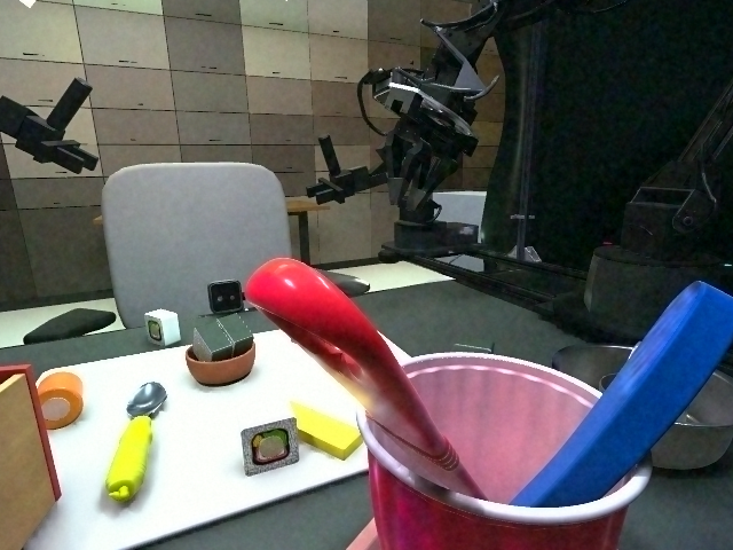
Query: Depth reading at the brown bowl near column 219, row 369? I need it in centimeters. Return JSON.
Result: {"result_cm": 36.7}
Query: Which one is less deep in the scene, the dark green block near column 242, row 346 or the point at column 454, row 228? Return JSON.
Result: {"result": "dark green block near column 242, row 346"}
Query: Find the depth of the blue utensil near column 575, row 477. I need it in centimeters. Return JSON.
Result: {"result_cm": 12.6}
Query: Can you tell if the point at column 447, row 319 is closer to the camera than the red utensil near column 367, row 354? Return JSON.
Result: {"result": false}
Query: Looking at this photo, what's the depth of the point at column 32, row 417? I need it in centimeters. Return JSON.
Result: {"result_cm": 22.4}
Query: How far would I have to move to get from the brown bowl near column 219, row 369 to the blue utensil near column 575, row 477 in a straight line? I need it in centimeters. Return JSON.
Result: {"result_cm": 31.4}
